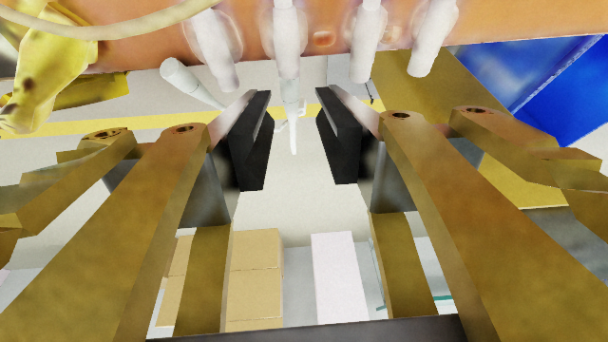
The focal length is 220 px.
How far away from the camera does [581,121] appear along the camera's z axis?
790 millimetres

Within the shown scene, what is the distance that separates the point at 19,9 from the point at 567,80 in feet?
4.542

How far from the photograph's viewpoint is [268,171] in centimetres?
145.1

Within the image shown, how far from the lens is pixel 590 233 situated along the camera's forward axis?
0.295 meters

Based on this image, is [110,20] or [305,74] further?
[305,74]

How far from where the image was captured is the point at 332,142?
8.7cm

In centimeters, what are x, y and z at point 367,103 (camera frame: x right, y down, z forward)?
(30.9, -33.2, 106.1)

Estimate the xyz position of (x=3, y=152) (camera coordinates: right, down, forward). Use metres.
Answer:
(-1.605, -0.099, 1.158)

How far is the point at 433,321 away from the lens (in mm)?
18

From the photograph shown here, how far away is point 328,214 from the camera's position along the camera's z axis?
6.715ft

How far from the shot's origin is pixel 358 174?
71mm

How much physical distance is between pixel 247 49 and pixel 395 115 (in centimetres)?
9.7

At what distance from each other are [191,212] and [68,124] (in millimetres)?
1497

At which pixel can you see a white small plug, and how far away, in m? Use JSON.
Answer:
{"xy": [293, 91], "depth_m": 0.127}

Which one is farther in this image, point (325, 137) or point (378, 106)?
point (378, 106)

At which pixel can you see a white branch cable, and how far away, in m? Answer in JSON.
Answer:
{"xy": [292, 131], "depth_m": 0.160}

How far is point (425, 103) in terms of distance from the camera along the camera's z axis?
1.549ft

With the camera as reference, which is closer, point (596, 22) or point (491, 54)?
point (596, 22)

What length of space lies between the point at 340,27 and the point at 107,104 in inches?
49.91
